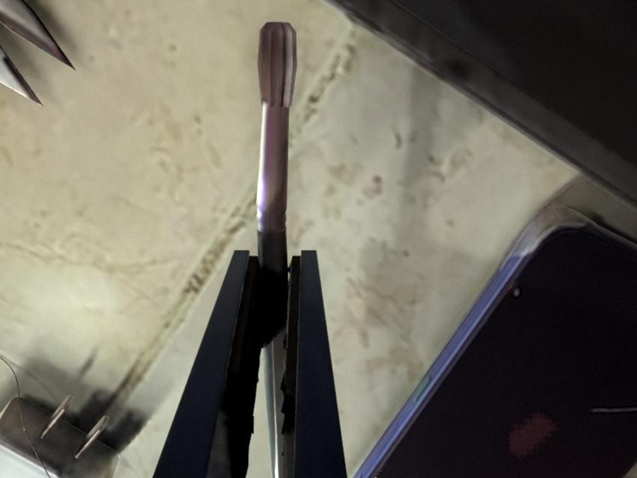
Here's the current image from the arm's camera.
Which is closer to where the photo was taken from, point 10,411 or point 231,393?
That's point 231,393.

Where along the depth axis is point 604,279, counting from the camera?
8.2 inches, roughly.

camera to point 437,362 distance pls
8.9 inches.

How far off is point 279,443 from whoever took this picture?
Roughly 7.6 inches from the viewpoint.

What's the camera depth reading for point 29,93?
The depth is 7.4 inches.

